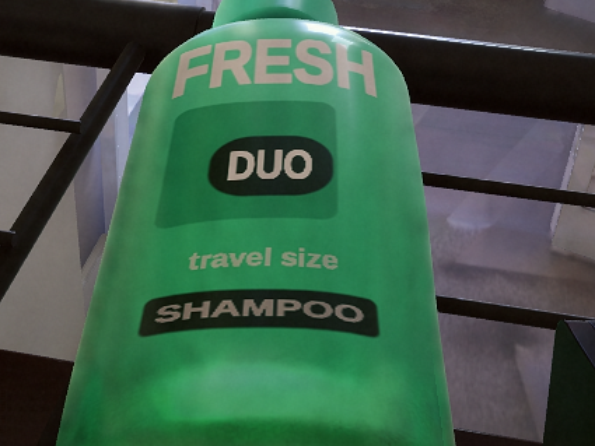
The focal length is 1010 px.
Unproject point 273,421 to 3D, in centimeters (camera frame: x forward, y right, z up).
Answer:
(8.7, -0.2, -1.7)

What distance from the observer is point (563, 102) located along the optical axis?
18.7 centimetres

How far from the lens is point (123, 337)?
3.88 inches

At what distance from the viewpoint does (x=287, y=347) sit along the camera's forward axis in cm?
9.4

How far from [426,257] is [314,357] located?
26 mm

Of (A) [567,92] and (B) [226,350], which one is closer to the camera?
(B) [226,350]

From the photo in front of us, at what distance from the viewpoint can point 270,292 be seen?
0.100 meters

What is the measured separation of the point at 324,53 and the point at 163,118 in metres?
0.024

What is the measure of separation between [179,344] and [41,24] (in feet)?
0.383

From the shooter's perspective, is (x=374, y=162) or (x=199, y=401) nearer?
(x=199, y=401)

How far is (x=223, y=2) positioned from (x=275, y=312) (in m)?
0.079

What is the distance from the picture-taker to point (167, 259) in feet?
0.349

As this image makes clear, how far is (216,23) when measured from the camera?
0.519ft

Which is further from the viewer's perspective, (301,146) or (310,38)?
(310,38)

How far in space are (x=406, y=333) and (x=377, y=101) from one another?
0.042 meters

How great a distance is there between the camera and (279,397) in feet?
0.292

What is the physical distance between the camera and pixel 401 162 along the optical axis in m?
0.124

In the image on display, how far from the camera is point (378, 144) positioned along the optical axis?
0.124m

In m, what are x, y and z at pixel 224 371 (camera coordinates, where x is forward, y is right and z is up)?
(0.092, -0.007, -0.013)

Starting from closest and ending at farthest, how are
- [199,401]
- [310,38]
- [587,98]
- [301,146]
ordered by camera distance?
[199,401] → [301,146] → [310,38] → [587,98]

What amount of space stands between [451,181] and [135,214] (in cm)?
6.1

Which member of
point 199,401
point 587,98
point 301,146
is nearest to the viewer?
point 199,401

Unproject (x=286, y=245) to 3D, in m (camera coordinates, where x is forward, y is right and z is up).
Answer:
(0.106, -0.001, -0.002)
